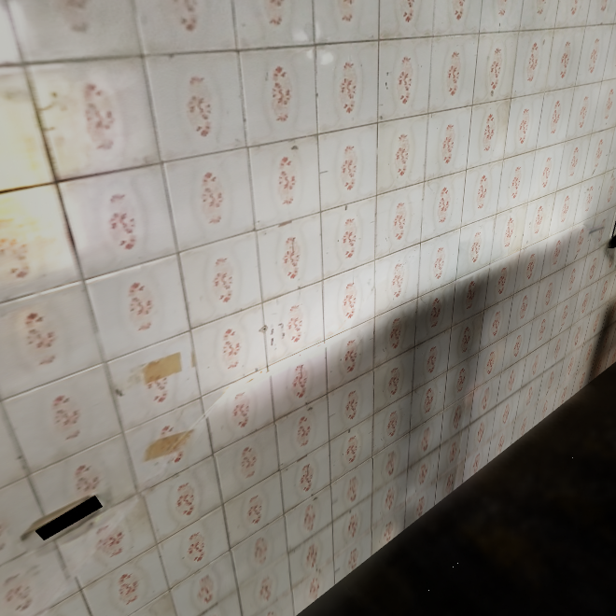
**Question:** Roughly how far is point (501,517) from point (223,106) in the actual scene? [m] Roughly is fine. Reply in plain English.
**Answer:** 1.6 metres or so.

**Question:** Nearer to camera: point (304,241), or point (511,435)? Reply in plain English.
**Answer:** Point (304,241).

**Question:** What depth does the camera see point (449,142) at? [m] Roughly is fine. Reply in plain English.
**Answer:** Depth: 1.2 metres.

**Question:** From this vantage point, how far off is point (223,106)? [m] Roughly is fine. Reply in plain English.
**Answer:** Somewhere near 0.8 metres.

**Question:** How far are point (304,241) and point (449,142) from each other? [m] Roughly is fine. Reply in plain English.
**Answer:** The distance is about 0.4 metres.

